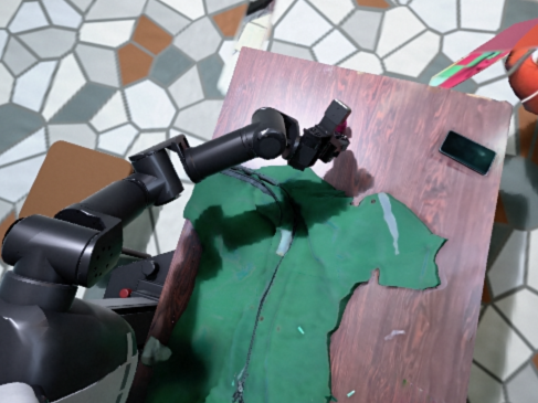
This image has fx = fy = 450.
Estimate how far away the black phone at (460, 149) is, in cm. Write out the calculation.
Physical size ≈ 14.9 cm
Edges: (442, 140), (491, 164)
Apparent size = √((491 - 442)² + (164 - 140)²) = 55 px
Distance = focal length × physical size / apparent size = 450 × 14.9 / 55 = 121.9 cm
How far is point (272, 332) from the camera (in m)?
1.181
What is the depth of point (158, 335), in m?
1.231
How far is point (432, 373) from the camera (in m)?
1.150
